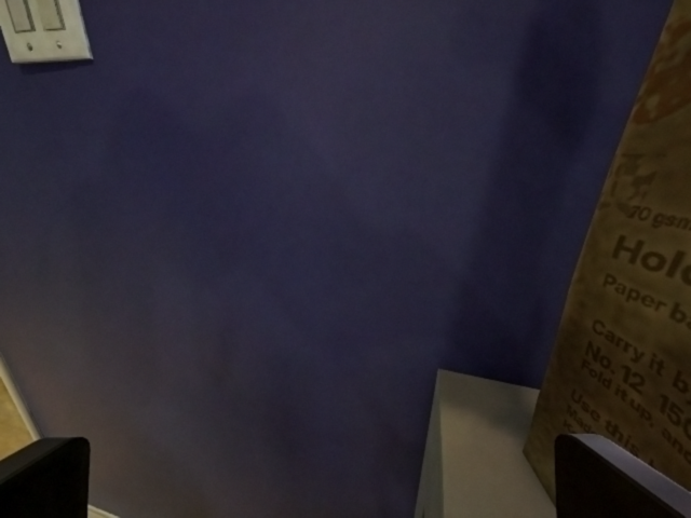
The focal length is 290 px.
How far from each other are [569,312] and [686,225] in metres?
0.084

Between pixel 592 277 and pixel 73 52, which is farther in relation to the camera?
pixel 73 52

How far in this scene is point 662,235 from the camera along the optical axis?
14.7 centimetres

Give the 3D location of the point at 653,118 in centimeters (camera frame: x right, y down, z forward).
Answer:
(16.3, -7.5, 15.1)

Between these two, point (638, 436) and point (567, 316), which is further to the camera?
point (567, 316)

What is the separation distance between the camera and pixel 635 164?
0.159m

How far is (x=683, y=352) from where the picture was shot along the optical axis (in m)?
0.138

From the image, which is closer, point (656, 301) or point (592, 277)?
point (656, 301)

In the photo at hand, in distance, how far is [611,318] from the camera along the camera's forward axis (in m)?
0.174

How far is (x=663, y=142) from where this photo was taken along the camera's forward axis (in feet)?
0.482

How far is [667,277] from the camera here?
14.5 cm

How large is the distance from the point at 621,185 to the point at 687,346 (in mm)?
90

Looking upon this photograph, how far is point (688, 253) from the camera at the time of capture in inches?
5.40

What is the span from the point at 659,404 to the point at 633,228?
3.73 inches

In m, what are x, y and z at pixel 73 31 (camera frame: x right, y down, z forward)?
(-0.315, -0.264, 0.331)

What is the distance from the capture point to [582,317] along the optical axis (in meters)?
0.193

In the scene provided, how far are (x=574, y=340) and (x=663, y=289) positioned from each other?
0.067 metres
